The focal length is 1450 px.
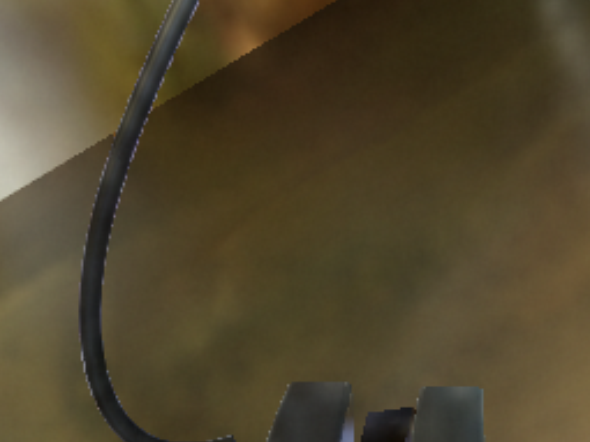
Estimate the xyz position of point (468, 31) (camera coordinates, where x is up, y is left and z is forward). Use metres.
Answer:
(0.048, -0.044, 0.364)

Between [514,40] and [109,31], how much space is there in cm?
12.5

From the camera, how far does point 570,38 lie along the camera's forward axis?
334 mm

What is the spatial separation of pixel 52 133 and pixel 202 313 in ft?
0.402

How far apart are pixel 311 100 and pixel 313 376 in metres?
0.114

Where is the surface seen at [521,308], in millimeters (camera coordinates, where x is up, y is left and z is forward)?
(-16, -42, 265)

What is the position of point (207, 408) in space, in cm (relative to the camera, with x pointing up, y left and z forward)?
(-3.8, 1.8, 29.4)

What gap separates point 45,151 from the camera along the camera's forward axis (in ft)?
1.408

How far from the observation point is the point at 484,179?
306 mm

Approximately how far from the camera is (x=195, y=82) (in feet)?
1.400

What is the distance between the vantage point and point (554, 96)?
0.318 meters

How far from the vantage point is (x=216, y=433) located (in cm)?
28.6

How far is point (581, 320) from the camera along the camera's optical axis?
253 millimetres

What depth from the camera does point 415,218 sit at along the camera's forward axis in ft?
1.013

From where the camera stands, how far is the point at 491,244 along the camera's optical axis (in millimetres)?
287
